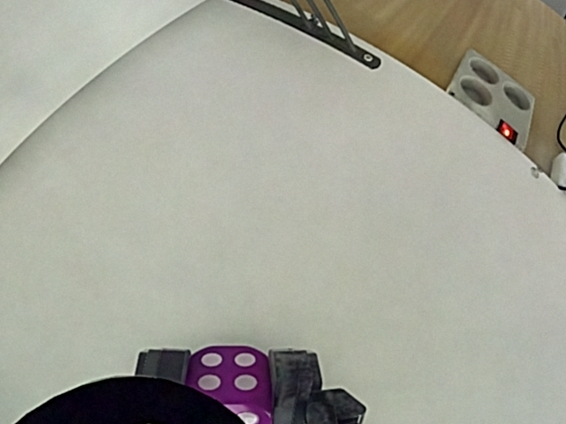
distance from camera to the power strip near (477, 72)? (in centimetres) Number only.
29.1
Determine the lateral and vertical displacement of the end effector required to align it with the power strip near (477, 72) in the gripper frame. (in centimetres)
right by 26.9; up by 18.7
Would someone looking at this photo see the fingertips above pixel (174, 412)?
yes
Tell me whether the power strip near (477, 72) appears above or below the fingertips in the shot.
above
